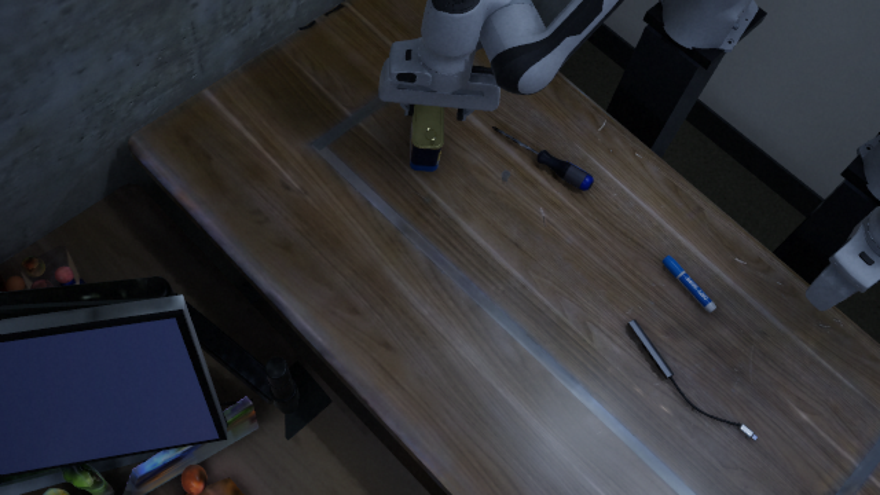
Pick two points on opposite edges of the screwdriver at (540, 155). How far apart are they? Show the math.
True size ~ 21.5 cm
Opposite edges: (492, 126), (591, 185)
Apparent size = sqrt((591 - 492)**2 + (185 - 126)**2) = 115 px
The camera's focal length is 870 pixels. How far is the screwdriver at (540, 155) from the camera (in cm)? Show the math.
Distance from the camera = focal length * true size / apparent size = 870 * 21.5 / 115 = 162.7 cm
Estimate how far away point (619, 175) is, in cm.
161.0
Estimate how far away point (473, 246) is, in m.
1.506
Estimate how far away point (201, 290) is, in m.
1.556
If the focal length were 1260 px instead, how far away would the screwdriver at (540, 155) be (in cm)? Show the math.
Distance from the camera = focal length * true size / apparent size = 1260 * 21.5 / 115 = 235.6 cm
